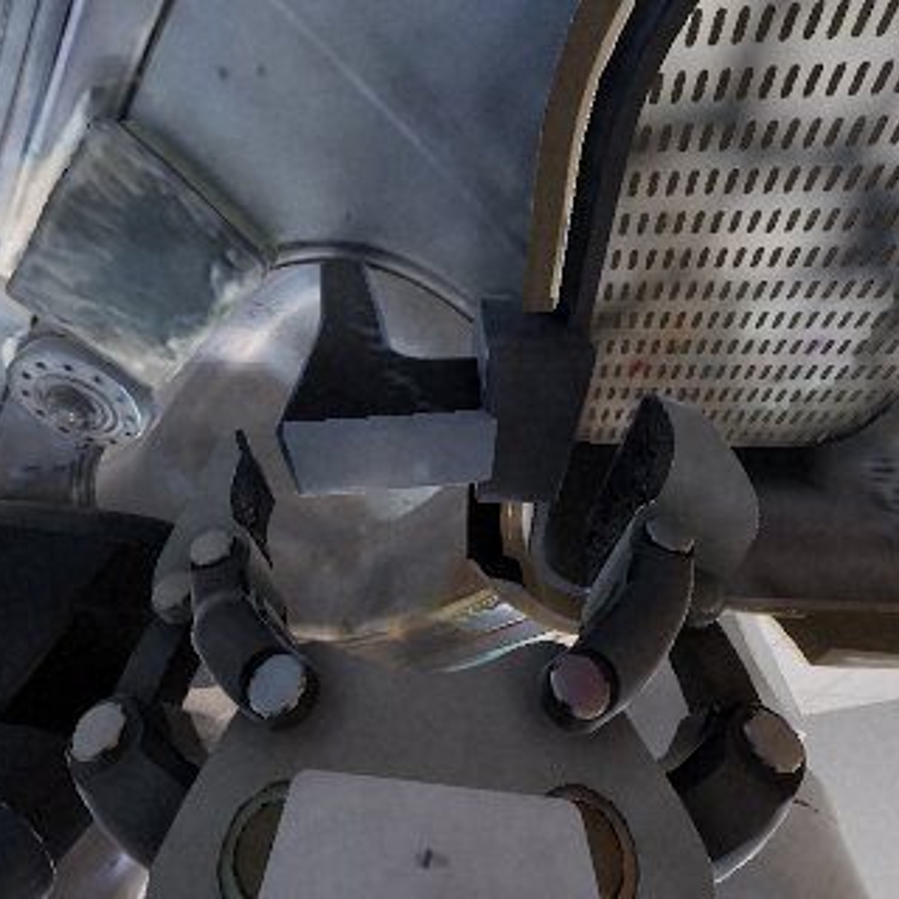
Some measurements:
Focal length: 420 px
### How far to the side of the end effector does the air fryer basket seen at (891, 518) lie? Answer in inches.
right by 9.2

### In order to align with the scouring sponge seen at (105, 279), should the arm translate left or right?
left

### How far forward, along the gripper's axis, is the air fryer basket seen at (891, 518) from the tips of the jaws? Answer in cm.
2.1

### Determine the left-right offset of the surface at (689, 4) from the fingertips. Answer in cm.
right by 4.2

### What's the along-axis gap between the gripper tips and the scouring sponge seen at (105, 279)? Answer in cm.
10.1

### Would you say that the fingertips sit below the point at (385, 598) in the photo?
No.

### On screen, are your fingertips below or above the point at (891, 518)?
Above.

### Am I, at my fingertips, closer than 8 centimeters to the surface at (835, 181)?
No.

